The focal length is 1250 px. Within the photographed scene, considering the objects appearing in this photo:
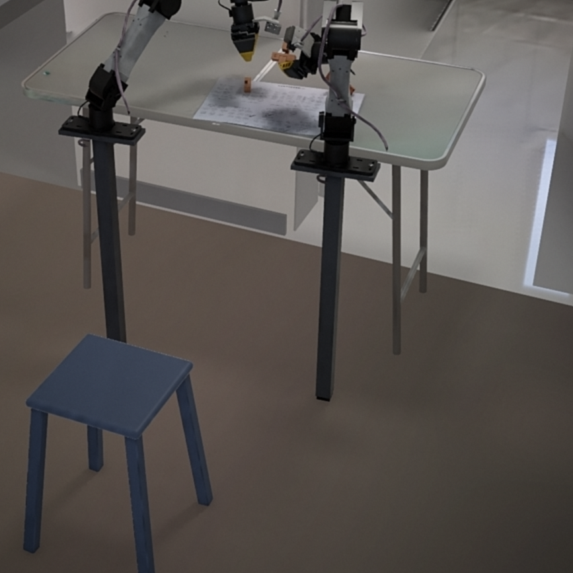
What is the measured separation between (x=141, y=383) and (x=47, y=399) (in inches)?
8.28

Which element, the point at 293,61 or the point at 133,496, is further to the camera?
the point at 293,61

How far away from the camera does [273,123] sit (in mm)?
3288

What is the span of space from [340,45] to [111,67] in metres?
0.647

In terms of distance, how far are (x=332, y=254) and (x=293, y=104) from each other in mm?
457

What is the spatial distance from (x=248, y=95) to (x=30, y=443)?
1170 mm

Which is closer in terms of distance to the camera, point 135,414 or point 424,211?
point 135,414

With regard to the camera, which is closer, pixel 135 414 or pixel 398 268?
pixel 135 414

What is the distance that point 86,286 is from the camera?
390.5 centimetres

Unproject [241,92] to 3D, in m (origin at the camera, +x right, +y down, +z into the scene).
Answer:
(-0.124, -0.537, 3.444)

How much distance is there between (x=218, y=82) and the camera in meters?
3.490

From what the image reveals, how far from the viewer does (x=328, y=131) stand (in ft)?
9.971

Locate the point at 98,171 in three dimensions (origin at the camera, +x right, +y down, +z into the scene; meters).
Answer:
(-0.494, -0.302, 3.268)

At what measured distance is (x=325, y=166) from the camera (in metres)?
3.056

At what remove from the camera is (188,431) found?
9.768 ft

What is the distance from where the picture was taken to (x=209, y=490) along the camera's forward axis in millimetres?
3111

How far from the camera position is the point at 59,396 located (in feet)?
9.065
